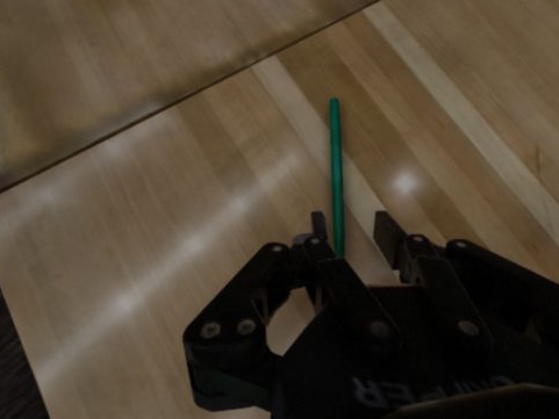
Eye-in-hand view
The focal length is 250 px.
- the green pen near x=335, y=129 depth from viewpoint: 20.4 centimetres
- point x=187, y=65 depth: 23.6 centimetres
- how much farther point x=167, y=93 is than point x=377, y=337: 16.8 centimetres
